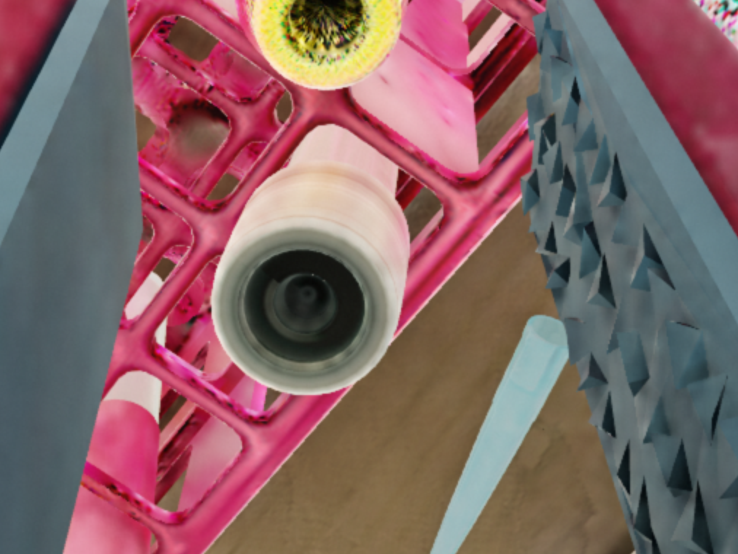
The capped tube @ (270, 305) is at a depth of 4.3 inches.
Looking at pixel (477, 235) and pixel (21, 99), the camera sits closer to pixel (21, 99).
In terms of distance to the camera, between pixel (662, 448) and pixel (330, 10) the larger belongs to pixel (330, 10).
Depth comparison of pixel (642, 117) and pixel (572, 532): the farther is pixel (572, 532).
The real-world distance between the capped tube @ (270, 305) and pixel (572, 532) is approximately 6.1 inches.
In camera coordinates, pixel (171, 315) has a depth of 9.1 inches.
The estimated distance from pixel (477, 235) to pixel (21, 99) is 3.2 inches.
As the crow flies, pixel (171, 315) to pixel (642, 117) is 6.7 inches.
